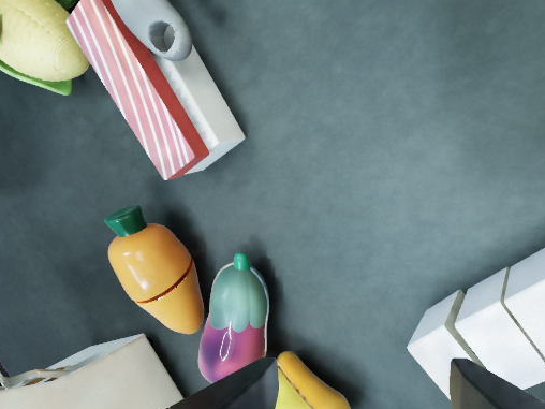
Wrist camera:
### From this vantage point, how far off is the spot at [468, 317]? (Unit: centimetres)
14.5 cm.

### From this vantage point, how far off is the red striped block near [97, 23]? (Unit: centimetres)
21.5 cm.

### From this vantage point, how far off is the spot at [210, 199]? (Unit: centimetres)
25.4 cm.

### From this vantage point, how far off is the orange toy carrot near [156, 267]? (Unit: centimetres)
24.3 cm.

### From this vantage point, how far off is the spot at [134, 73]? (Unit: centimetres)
21.1 cm.

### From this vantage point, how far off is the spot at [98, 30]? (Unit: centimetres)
21.6 cm.

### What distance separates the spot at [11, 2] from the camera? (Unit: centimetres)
I'd estimate 24.0 cm.

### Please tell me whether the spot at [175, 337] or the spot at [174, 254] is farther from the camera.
the spot at [175, 337]

